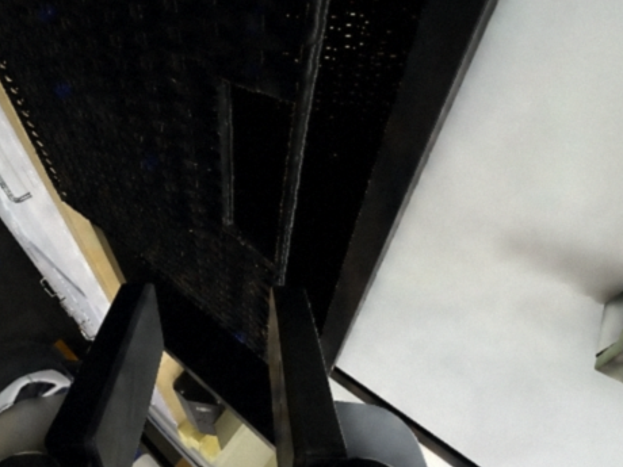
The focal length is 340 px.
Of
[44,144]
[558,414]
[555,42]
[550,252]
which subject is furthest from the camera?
[44,144]

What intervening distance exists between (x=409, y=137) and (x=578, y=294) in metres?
0.084

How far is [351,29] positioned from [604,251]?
387 millimetres

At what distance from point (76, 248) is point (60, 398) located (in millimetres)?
559

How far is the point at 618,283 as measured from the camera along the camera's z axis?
0.457 feet

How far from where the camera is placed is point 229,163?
0.170 metres

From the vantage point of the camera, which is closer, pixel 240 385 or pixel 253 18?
pixel 253 18

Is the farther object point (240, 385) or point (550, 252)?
point (240, 385)

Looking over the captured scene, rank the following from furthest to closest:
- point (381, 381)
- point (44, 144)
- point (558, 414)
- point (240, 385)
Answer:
point (240, 385) → point (44, 144) → point (381, 381) → point (558, 414)

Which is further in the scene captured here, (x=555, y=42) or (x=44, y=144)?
(x=44, y=144)

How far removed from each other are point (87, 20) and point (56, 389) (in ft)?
4.939

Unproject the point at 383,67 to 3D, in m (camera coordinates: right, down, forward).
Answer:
(0.071, -0.186, 0.442)

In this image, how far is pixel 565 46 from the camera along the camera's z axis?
114 mm

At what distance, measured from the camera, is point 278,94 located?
0.130 metres

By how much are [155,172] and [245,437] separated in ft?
4.718

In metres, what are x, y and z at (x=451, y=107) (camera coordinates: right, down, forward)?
(0.043, -0.041, 0.134)

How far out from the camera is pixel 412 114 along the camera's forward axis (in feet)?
0.445

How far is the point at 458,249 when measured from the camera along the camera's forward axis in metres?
0.162

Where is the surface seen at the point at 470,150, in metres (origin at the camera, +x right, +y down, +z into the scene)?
(0.051, -0.027, 0.139)

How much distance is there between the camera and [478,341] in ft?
0.604

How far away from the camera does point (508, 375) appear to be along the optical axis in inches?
7.32

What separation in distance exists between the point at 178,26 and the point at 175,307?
0.617m

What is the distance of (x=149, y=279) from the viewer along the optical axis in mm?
549
